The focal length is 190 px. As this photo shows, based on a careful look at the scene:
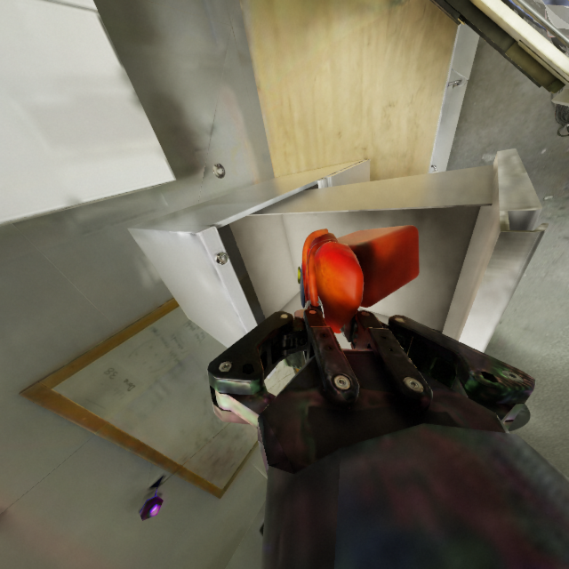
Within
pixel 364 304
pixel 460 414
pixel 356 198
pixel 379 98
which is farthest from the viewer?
pixel 379 98

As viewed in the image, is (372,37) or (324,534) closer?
(324,534)

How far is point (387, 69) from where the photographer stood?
0.531 meters

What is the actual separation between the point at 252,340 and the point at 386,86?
0.811 m

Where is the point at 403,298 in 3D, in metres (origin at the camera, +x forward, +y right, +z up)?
(0.475, 0.295, -0.034)

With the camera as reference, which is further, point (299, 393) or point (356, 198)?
point (356, 198)

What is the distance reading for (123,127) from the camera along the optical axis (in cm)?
55.2

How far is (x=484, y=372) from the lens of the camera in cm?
7.9

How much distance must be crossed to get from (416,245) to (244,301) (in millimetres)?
281

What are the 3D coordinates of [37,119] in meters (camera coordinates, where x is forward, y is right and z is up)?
(0.445, -0.574, 0.384)

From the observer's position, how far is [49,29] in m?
0.431

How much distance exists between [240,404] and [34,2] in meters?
0.902

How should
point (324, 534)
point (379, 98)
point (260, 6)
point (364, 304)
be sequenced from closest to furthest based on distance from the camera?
1. point (324, 534)
2. point (364, 304)
3. point (379, 98)
4. point (260, 6)

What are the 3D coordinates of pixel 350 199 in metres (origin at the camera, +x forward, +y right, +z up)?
(0.298, 0.103, 0.133)

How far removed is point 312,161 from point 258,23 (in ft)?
1.511

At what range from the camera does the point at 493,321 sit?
0.421 feet

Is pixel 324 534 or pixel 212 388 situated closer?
pixel 324 534

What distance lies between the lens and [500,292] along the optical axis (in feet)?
0.384

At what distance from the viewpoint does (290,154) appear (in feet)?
2.771

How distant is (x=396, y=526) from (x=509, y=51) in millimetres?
613

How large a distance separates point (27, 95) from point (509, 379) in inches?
34.79

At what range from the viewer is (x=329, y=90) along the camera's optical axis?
63.6cm

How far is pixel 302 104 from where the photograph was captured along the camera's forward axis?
2.324 ft
